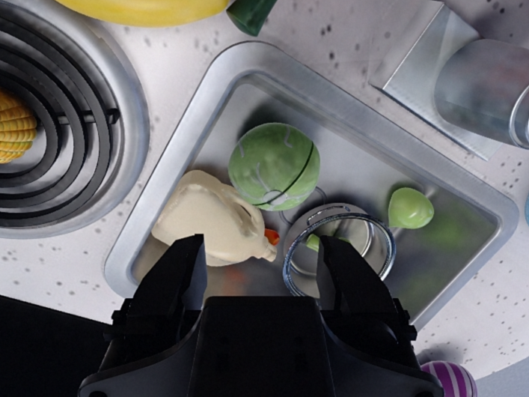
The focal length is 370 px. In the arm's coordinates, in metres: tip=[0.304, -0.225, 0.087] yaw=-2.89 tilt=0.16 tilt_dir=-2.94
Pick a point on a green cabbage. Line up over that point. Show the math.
Green cabbage: pixel (275, 151)
Spot straight below the gripper: (239, 167)
Offset right in the picture ≈ 0.023 m
Offset up in the picture ≈ 0.013 m
Picture right, in the arm's axes = (cos(yaw), sin(yaw)) = (cos(-2.89), sin(-2.89)) = (-0.969, -0.249)
Picture up, in the arm's axes = (-sin(yaw), cos(yaw)) = (0.249, -0.969)
Move = offset right × picture right + offset up × picture up = 0.023 × (-0.969, -0.249) + 0.013 × (0.249, -0.969) = (-0.019, -0.018) m
Goal = tip + move = (0.304, -0.225) + (-0.019, -0.018) = (0.285, -0.243) m
Distance to move = √((-0.019)² + (-0.018)²) = 0.026 m
Lined up to begin with (within 0.02 m)? 0.026 ≥ 0.02, so no
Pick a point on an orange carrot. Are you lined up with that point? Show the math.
Orange carrot: pixel (255, 12)
Spot straight below the gripper: (239, 167)
Offset right in the picture ≈ 0.005 m
Offset up in the picture ≈ 0.095 m
Picture right, in the arm's axes = (cos(yaw), sin(yaw)) = (cos(-2.89), sin(-2.89)) = (-0.969, -0.249)
Picture up, in the arm's axes = (-sin(yaw), cos(yaw)) = (0.249, -0.969)
Move = offset right × picture right + offset up × picture up = 0.005 × (-0.969, -0.249) + 0.095 × (0.249, -0.969) = (0.019, -0.093) m
Goal = tip + move = (0.304, -0.225) + (0.019, -0.093) = (0.323, -0.318) m
Distance to move = √(0.019² + (-0.093)²) = 0.095 m
Lined up (within 0.02 m)? 0.095 ≥ 0.02, so no
